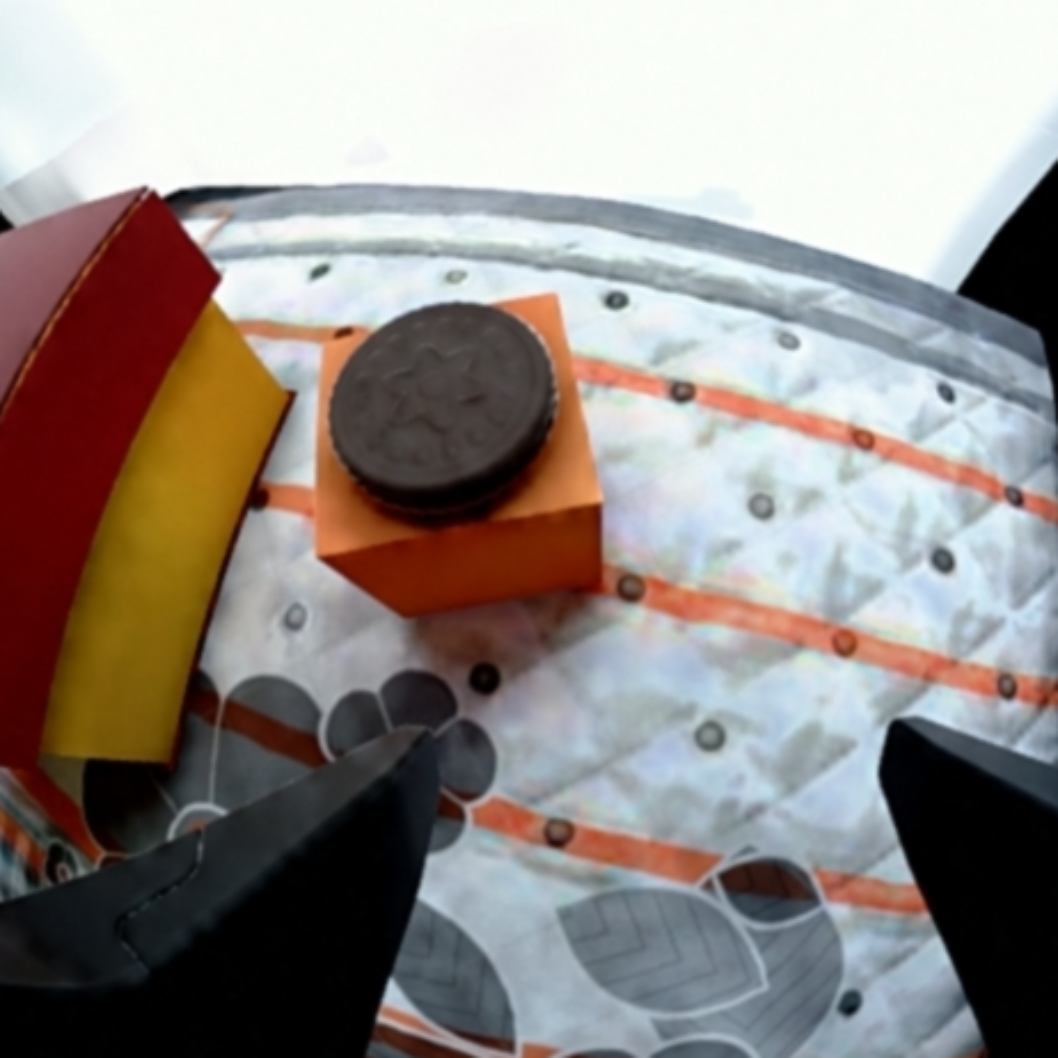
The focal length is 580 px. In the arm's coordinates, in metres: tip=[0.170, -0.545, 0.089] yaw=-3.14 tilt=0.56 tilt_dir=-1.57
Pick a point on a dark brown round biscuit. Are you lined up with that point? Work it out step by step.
Dark brown round biscuit: at (397, 404)
Where the gripper would land: (635, 753)
Gap right in the picture ≈ -0.049 m
Gap up in the picture ≈ 0.065 m
Picture right, in the arm's axes = (cos(yaw), sin(yaw)) = (cos(-3.14), sin(-3.14)) = (-1.000, -0.002)
Picture up, in the arm's axes = (-sin(yaw), cos(yaw)) = (0.002, -1.000)
Move = gap right × picture right + gap up × picture up = -0.049 × (-1.000, -0.002) + 0.065 × (0.002, -1.000) = (0.049, -0.065) m
New position = tip + move = (0.170, -0.545) + (0.049, -0.065) = (0.219, -0.610) m
Length of the move = √(0.049² + (-0.065)²) = 0.081 m
Lined up (within 0.02 m)? 0.081 ≥ 0.02, so no
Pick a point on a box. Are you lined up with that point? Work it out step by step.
Box: at (117, 488)
Where the gripper would land: (635, 753)
Gap right in the picture ≈ -0.134 m
Gap up in the picture ≈ 0.055 m
Picture right, in the arm's axes = (cos(yaw), sin(yaw)) = (cos(-3.14), sin(-3.14)) = (-1.000, -0.002)
Picture up, in the arm's axes = (-sin(yaw), cos(yaw)) = (0.002, -1.000)
Move = gap right × picture right + gap up × picture up = -0.134 × (-1.000, -0.002) + 0.055 × (0.002, -1.000) = (0.134, -0.055) m
New position = tip + move = (0.170, -0.545) + (0.134, -0.055) = (0.304, -0.600) m
Length of the move = √(0.134² + (-0.055)²) = 0.145 m
Lined up (within 0.02 m)? 0.145 ≥ 0.02, so no
